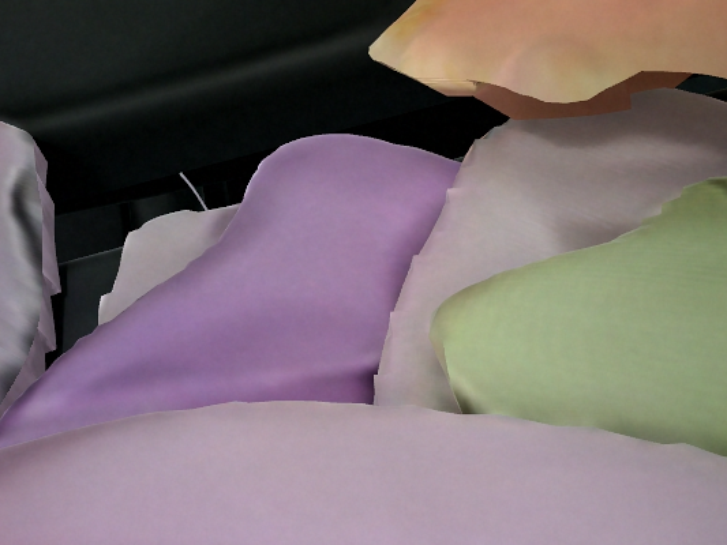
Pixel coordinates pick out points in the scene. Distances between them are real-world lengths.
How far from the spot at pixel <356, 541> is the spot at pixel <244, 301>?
Approx. 77mm.
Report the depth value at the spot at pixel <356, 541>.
Approx. 121mm.
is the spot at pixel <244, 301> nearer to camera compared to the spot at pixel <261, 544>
No.
